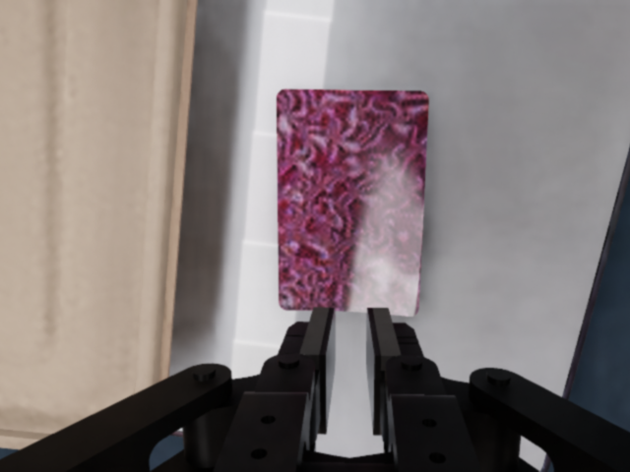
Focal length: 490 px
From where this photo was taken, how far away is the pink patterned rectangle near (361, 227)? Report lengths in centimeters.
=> 19.2cm.
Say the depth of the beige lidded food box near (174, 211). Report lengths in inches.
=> 6.1in.
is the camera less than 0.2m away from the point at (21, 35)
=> Yep.
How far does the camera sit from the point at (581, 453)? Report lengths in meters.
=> 0.081m.
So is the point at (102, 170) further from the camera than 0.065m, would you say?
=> Yep.
